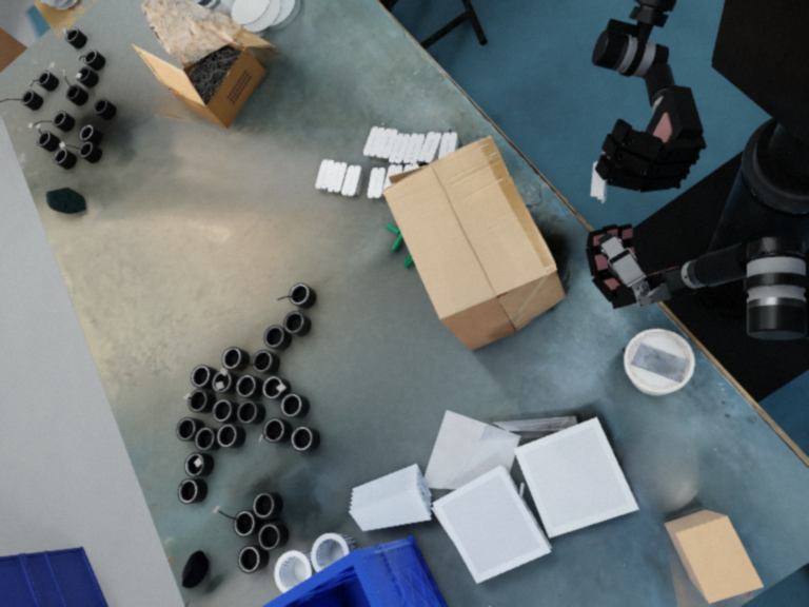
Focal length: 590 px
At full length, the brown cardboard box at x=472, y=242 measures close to 415mm.
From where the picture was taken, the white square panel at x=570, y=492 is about 1152mm away.
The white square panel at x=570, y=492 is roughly 177mm across.
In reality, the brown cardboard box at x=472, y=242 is 231mm wide.
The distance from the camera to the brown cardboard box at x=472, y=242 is 1093mm.
